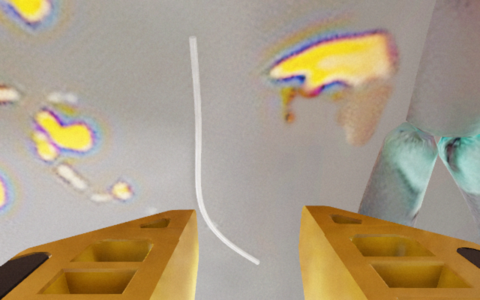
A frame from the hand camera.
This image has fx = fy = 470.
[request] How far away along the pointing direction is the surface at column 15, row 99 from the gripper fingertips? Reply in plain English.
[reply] For the fingertips to be even with the surface at column 15, row 99, the arm must advance 2.4 centimeters.
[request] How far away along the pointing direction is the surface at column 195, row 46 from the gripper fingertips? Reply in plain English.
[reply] For the fingertips to be even with the surface at column 195, row 46, the arm must advance 2.3 centimeters.
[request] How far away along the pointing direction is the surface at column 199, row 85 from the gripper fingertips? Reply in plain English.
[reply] For the fingertips to be even with the surface at column 199, row 85, the arm must advance 2.6 centimeters.
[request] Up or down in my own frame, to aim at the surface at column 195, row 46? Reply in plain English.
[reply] To point right at the surface at column 195, row 46, the image-frame shift for the gripper is up.
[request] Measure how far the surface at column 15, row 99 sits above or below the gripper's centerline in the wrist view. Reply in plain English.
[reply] For the arm to point straight at the surface at column 15, row 99, its up/down shift in the gripper's own frame is 2.2 centimeters up.
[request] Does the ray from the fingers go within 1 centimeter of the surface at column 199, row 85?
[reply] nope
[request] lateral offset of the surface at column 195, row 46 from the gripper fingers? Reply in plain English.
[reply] The TCP must translate sideways to align with the surface at column 195, row 46, by 1.3 centimeters to the left.
